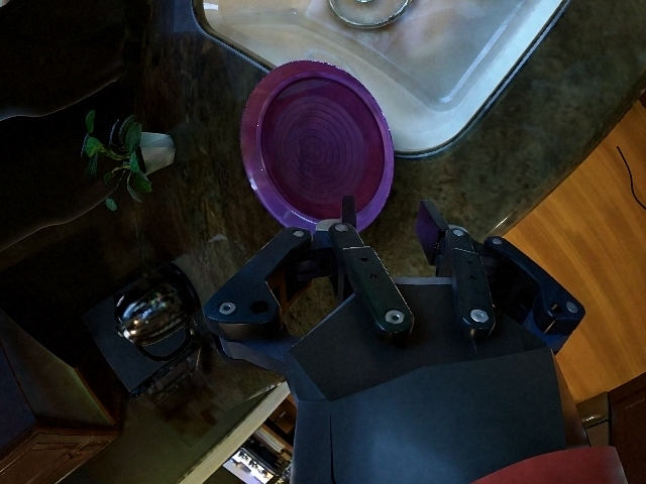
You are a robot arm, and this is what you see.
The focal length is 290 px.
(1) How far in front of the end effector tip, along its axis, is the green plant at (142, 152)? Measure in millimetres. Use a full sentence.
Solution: Projected onto the approach axis, the distance from the fingertips to the green plant at (142, 152) comes to 230 millimetres.
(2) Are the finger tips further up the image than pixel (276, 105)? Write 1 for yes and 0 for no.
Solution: 0.
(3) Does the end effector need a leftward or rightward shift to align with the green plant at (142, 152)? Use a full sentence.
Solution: Relative to the gripper, the green plant at (142, 152) is on the left.
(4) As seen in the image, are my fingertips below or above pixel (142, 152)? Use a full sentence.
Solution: In the image, the fingertips are below pixel (142, 152).
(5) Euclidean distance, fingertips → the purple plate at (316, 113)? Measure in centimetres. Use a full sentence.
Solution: The purple plate at (316, 113) is located 15 centimetres from the end effector's fingertips.
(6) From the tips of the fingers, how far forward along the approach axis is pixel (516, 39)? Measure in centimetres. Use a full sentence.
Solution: Along the gripper's pointing direction, pixel (516, 39) lies ahead of the fingertips by 8 centimetres.
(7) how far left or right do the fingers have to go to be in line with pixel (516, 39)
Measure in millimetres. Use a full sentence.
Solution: Measured left/right from the fingertips, pixel (516, 39) sits 123 millimetres to the right.
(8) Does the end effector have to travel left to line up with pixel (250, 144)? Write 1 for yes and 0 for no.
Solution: 1
